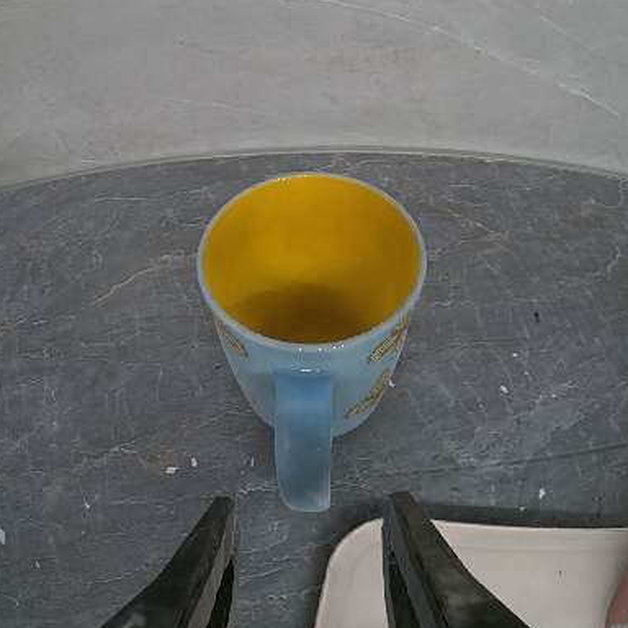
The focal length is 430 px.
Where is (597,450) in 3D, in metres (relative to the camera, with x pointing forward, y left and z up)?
(0.221, -0.182, -0.085)

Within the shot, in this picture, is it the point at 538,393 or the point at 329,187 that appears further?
the point at 538,393

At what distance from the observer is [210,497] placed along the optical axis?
0.703 feet

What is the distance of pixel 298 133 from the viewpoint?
1.253ft

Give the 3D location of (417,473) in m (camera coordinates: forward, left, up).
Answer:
(0.221, -0.058, -0.088)

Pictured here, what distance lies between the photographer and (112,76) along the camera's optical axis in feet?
1.028

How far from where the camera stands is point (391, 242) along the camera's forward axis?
18.1 centimetres

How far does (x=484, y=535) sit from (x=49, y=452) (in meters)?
0.263

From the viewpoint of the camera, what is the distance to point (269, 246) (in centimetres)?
20.6

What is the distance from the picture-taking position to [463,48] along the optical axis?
11.96 inches

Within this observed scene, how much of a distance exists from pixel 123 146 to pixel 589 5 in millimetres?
459

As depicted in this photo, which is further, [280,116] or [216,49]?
[280,116]

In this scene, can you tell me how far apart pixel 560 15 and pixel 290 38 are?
0.772 feet

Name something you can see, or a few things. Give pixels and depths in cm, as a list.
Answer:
- blue mug (318, 249): 21.8 cm

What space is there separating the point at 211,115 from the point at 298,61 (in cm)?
9.6

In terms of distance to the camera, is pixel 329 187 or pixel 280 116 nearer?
pixel 329 187

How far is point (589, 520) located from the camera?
0.198 meters

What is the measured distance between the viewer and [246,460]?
226 mm
